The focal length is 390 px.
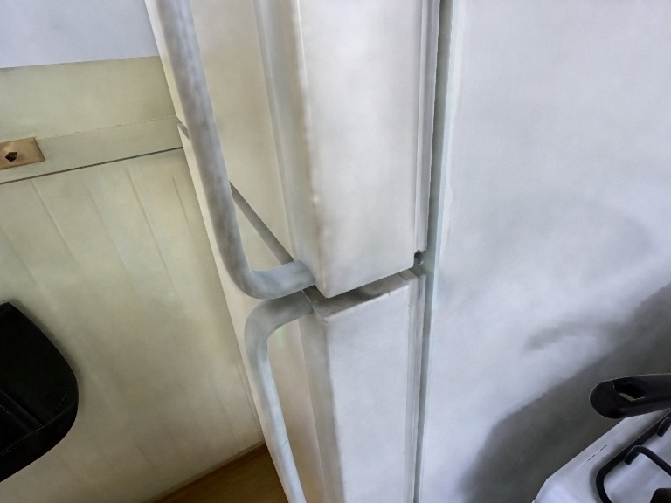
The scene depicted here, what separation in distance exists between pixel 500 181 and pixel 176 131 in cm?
76.7

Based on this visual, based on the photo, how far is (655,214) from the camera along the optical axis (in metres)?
0.402

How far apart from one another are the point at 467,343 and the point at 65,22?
839 millimetres

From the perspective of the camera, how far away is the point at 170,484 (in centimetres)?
129.4

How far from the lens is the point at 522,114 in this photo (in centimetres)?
25.2

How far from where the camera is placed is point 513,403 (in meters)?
0.449

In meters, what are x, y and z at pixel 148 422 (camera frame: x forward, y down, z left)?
(1.147, 0.496, 0.542)

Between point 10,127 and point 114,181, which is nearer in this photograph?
point 10,127

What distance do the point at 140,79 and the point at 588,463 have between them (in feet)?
3.082

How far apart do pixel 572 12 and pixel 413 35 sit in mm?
120

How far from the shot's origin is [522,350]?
1.310ft

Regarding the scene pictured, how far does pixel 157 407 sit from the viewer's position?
44.91 inches

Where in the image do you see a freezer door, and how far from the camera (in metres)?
(356, 105), 0.197 metres

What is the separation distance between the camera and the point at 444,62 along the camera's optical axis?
21.3cm

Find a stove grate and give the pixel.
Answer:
(632, 452)

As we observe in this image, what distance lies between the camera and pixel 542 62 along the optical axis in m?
0.240

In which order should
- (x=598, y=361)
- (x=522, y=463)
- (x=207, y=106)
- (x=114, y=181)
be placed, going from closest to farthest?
(x=207, y=106)
(x=598, y=361)
(x=522, y=463)
(x=114, y=181)

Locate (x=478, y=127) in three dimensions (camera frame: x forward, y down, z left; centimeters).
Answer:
(24.0, -7.8, -9.0)

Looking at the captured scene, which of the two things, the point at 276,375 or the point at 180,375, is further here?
the point at 180,375
